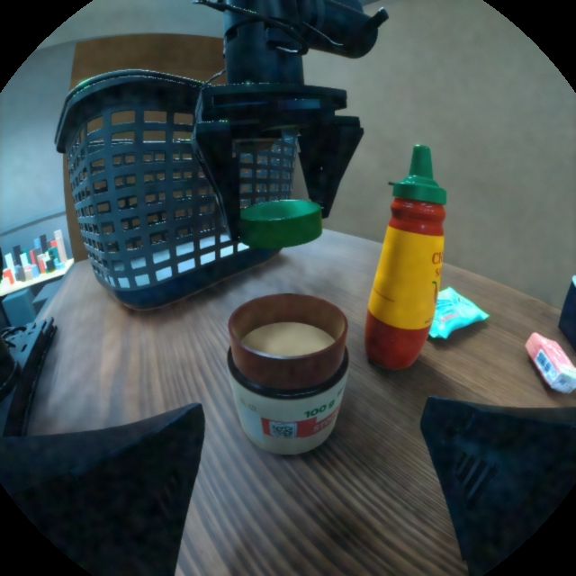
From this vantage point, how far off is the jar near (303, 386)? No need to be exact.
4 inches

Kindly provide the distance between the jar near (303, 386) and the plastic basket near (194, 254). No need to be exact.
10 inches

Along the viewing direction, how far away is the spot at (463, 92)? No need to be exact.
12 inches

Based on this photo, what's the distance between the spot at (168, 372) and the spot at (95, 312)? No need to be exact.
8 inches

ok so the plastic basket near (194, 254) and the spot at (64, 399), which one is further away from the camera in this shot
the plastic basket near (194, 254)

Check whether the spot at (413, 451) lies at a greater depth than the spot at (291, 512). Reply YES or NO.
YES

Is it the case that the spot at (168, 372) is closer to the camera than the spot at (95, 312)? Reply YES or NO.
YES

